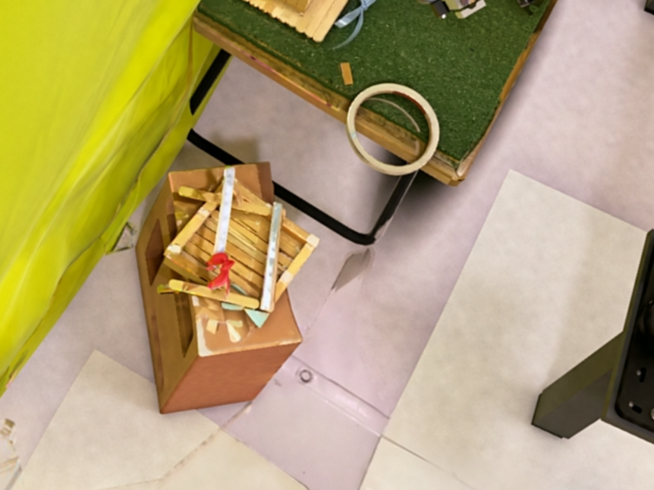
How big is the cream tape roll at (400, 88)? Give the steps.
Real size ≈ 9.3 cm
Edges: (358, 95), (426, 163)
Size in the image = √((426 − 358)² + (163 − 95)²) = 96 px
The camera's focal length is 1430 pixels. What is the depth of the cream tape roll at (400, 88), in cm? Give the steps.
Depth = focal length × real size ÷ size in the image = 1430 × 9.3 ÷ 96 = 138.5 cm
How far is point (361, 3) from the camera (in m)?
1.461
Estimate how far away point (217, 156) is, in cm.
164.9
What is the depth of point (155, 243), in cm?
151.1
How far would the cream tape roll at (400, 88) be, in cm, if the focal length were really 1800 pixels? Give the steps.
Depth = focal length × real size ÷ size in the image = 1800 × 9.3 ÷ 96 = 174.4 cm
